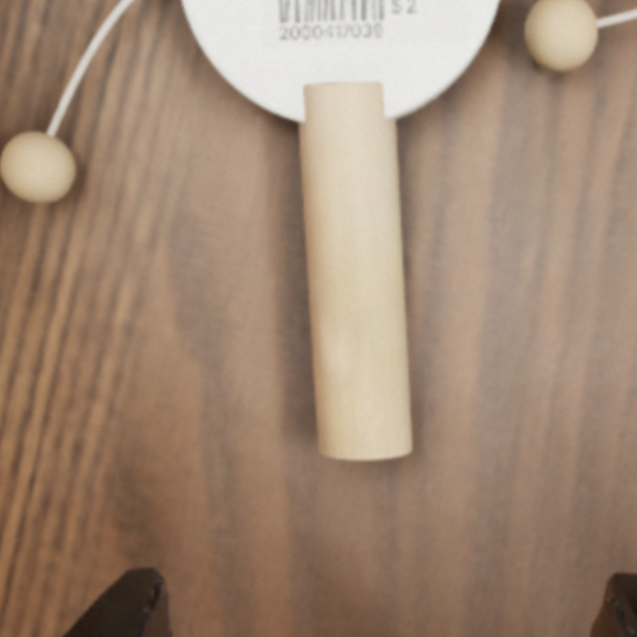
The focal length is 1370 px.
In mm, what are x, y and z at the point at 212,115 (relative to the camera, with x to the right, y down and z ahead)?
(-17, -33, 226)

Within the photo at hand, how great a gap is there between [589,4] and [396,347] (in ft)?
0.21

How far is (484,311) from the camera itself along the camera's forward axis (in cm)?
22.7

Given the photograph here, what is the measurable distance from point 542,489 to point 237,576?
0.05 metres

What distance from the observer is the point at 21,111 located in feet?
0.74

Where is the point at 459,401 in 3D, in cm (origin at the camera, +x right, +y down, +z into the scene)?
(2.4, 1.4, 22.9)

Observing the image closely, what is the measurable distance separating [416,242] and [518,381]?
29mm

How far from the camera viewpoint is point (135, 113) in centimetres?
22.6

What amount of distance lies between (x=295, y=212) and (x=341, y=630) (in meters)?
0.07

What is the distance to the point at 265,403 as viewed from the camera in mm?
231

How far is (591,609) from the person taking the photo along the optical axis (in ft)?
0.76

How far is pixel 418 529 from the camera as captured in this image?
0.760ft

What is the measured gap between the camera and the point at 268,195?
22.7 cm

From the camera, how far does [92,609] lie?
123 millimetres

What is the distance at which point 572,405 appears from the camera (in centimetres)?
22.8

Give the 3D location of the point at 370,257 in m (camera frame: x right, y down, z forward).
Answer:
(0.008, -0.009, 0.211)
